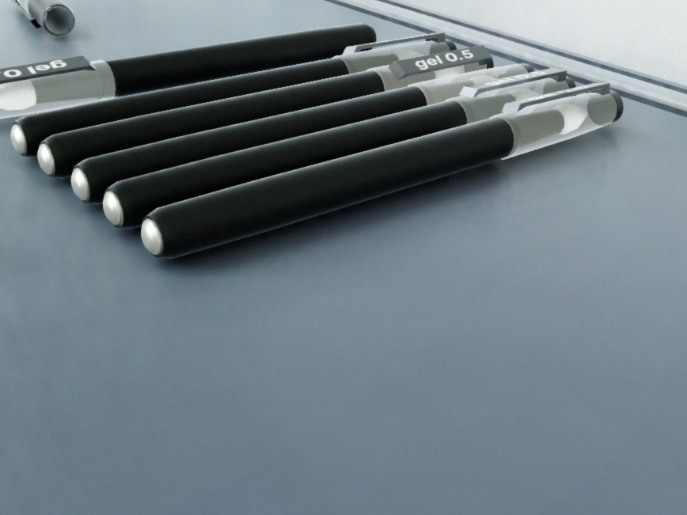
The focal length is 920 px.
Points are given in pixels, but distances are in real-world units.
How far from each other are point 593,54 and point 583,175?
4.23 inches

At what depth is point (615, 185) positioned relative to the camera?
224 millimetres

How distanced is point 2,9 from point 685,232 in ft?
0.903

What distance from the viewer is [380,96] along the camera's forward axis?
243 millimetres

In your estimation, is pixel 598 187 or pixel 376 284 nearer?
pixel 376 284

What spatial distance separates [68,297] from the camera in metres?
0.166

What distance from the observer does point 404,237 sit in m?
0.194

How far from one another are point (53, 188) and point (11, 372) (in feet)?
0.241

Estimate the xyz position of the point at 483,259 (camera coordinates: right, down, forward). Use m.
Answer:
(0.028, 0.000, 0.186)

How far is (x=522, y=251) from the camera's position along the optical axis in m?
0.190

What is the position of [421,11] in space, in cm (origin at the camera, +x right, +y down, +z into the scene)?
(3.2, -10.0, 37.4)

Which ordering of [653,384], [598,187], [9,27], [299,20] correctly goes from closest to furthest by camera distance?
1. [653,384]
2. [598,187]
3. [9,27]
4. [299,20]

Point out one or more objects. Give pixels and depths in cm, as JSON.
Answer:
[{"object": "black pen", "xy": [435, 161], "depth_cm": 21.3}]

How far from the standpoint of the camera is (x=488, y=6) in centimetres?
35.2

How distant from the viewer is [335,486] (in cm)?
12.4

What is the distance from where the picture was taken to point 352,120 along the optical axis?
0.768 feet

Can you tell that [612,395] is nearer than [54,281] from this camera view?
Yes
